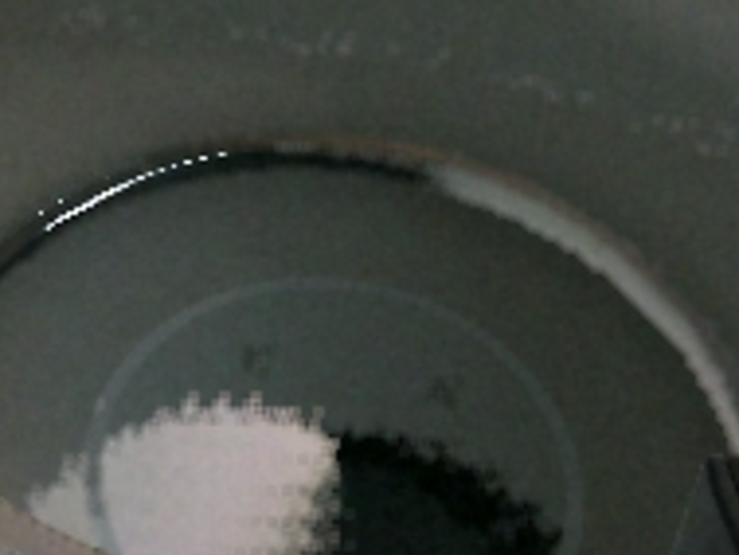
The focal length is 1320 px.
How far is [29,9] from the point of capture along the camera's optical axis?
285 mm

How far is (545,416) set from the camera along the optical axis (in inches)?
12.26

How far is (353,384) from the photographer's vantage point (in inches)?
12.21

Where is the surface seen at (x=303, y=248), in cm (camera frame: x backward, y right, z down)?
(-33.8, -1.7, -0.8)

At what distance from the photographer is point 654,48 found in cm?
30.7

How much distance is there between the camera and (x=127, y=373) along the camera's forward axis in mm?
304

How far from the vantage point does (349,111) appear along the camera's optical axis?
352 millimetres

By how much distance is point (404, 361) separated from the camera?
31.7 centimetres

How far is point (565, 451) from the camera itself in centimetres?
30.5

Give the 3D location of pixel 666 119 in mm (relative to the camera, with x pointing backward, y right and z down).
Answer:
(-315, 70, -38)

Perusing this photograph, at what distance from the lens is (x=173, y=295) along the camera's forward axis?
322 mm

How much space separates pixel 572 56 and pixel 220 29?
0.086 m

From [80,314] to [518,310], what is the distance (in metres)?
0.108

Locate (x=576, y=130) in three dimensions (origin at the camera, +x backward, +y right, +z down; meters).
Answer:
(-0.335, 0.052, -0.037)
